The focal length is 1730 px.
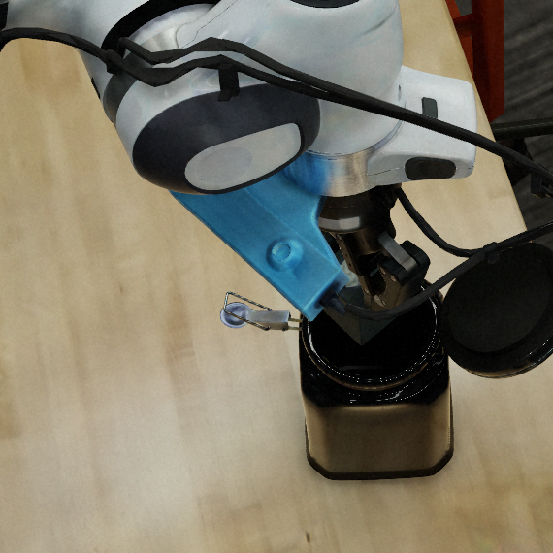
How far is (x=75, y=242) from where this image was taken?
156.7 cm

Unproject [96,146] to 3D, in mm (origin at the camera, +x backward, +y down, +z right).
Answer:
(-1620, -121, -169)

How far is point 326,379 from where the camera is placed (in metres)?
1.318

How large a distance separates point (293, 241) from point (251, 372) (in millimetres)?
434

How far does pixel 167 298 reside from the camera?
152.7 cm

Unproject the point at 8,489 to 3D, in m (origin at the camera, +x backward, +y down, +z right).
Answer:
(-1.445, 0.178, -0.225)

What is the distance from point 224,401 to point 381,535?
18.2 centimetres

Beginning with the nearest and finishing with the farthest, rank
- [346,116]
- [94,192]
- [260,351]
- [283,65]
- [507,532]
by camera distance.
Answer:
1. [283,65]
2. [346,116]
3. [507,532]
4. [260,351]
5. [94,192]

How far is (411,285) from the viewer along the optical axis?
1160 millimetres

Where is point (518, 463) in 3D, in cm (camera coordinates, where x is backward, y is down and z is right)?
(-141.4, 15.3, 19.9)

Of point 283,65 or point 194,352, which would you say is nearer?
point 283,65

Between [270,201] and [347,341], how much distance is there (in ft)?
1.266

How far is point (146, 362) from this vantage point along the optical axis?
149.6cm

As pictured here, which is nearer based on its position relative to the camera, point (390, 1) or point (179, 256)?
point (390, 1)

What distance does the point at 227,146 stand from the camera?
96.7 cm

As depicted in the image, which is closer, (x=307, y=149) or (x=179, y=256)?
(x=307, y=149)

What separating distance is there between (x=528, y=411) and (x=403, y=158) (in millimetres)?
444

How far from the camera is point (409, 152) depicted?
1053 millimetres

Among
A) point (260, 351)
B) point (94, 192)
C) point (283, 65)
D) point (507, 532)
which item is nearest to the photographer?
point (283, 65)

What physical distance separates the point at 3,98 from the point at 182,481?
17.68 inches

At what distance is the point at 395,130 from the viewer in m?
1.052

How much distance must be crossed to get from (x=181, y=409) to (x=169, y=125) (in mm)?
549

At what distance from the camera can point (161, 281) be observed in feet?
5.041
